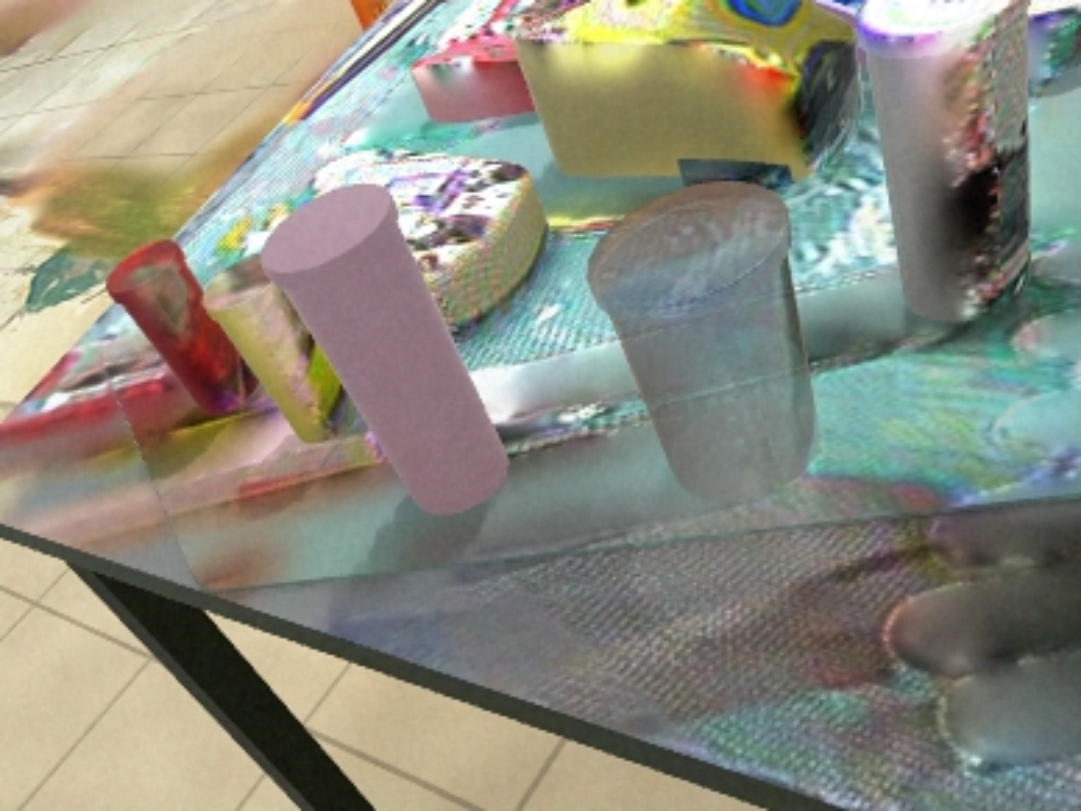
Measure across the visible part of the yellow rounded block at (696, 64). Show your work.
Actual size ≈ 16.9 cm
Edge pixels: (518, 64), (858, 64)
Size in the image = 858 − 518 = 340 px
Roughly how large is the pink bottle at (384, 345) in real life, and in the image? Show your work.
Actual size ≈ 13.9 cm
Edge pixels: (312, 200), (466, 509)
Size in the image = √((466 − 312)² + (509 − 200)²) = 345 px
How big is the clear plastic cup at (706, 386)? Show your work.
Actual size ≈ 11.2 cm
Edge pixels: (679, 189), (723, 501)
Size in the image = √((723 − 679)² + (501 − 189)²) = 315 px
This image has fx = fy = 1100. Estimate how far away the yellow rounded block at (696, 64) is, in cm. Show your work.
Depth = focal length × actual size / size in the image = 1100 × 16.9 / 340 = 54.7 cm
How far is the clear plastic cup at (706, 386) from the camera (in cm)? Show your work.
Depth = focal length × actual size / size in the image = 1100 × 11.2 / 315 = 39.1 cm
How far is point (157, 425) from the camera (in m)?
0.629
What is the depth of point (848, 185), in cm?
51.6
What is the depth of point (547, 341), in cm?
53.0
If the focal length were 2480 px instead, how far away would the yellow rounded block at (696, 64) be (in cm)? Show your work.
Depth = focal length × actual size / size in the image = 2480 × 16.9 / 340 = 123.3 cm
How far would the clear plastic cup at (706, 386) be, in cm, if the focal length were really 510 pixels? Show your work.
Depth = focal length × actual size / size in the image = 510 × 11.2 / 315 = 18.1 cm
